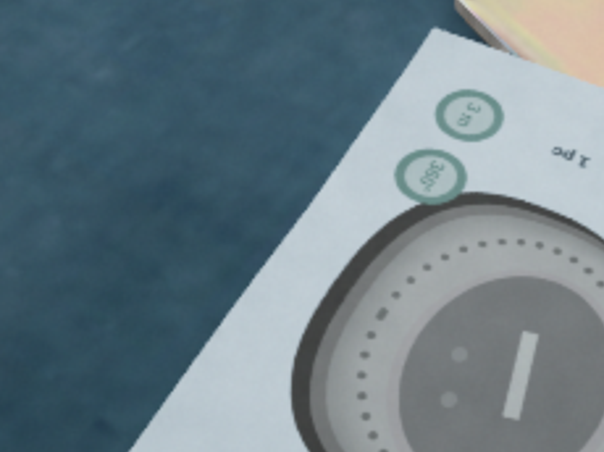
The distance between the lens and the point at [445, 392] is 30.1 cm.
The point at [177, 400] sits 30.3 cm from the camera.
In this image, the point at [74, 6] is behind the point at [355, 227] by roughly 20.4 cm.
